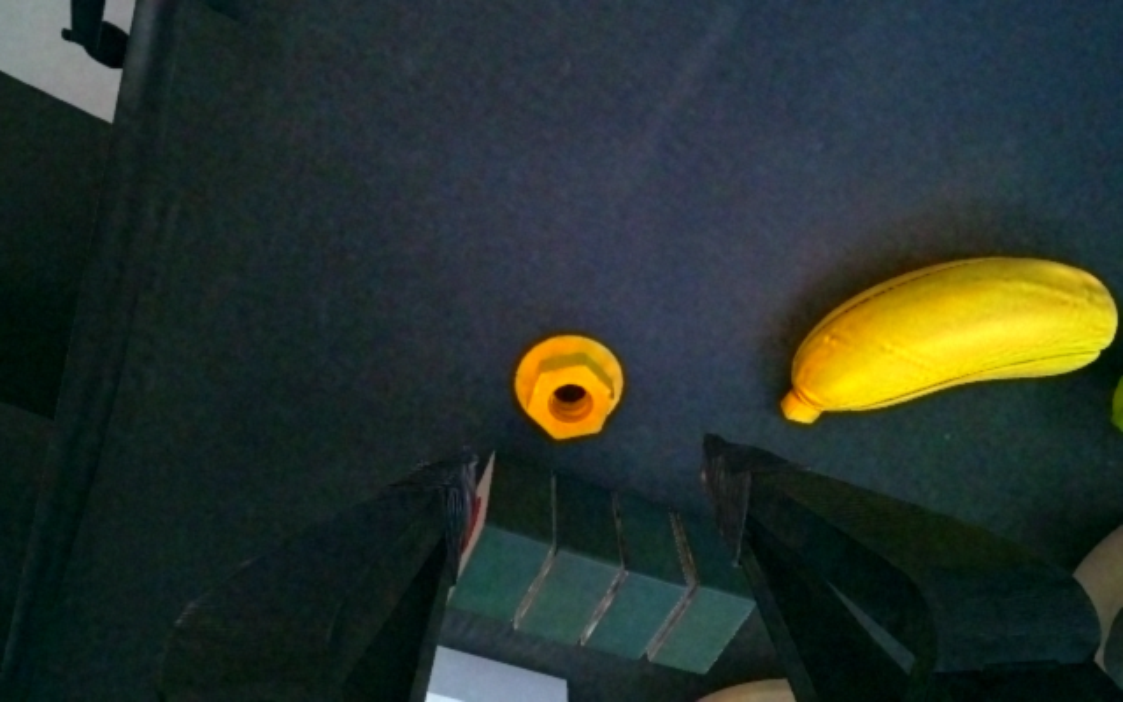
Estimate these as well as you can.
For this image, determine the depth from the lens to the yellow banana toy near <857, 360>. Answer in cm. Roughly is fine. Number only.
16
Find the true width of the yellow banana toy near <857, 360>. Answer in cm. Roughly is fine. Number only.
3
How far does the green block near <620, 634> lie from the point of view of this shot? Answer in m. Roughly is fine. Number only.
0.19
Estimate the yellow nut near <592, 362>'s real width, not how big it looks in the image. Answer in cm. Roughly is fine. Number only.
3
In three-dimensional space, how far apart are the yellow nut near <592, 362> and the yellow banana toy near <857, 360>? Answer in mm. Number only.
73
